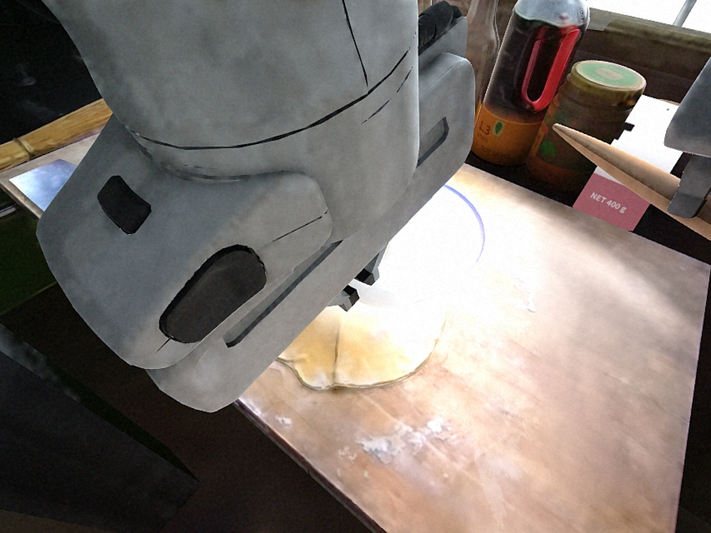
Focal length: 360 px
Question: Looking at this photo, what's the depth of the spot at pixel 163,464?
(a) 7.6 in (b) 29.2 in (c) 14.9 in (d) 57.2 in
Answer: (b) 29.2 in

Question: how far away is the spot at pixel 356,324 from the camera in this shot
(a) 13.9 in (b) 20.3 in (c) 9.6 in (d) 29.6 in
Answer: (a) 13.9 in

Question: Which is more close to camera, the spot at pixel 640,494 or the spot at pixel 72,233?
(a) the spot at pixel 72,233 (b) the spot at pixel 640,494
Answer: (a) the spot at pixel 72,233

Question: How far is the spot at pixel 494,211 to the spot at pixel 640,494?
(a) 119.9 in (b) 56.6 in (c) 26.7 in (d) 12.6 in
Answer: (d) 12.6 in

